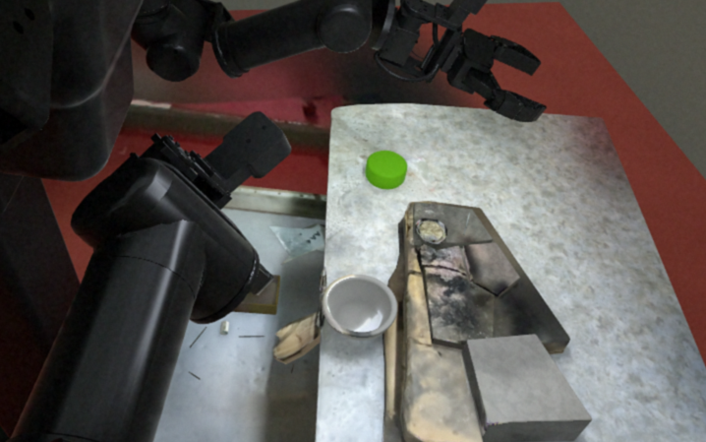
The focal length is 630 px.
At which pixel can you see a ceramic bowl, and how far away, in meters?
(349, 313), 0.771 meters

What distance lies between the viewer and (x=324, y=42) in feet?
2.873

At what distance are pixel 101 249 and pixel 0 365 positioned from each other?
2.275ft

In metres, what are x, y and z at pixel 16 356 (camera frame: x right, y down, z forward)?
(-0.506, 0.204, 0.941)

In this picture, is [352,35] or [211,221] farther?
[352,35]

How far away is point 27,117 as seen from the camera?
34.9cm

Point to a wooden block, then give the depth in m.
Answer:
(295, 344), 0.787 m

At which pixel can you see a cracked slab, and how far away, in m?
(450, 326), 0.735 m

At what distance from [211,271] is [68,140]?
9.99 inches

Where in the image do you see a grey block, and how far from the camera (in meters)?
(498, 375), 0.685 meters

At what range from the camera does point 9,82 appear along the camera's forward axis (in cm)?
33.5

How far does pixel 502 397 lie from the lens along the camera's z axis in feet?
2.192

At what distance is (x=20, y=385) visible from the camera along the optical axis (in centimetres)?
100.8

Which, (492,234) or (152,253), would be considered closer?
(152,253)

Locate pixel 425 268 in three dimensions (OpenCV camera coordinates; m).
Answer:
(0.091, 0.059, 0.790)

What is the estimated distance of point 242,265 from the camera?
0.478 m

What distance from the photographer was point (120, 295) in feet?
1.261

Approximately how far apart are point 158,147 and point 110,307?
182mm

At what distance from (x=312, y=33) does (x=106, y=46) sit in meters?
0.398

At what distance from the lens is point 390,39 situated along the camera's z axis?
35.48 inches

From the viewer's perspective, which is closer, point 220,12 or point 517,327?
point 517,327
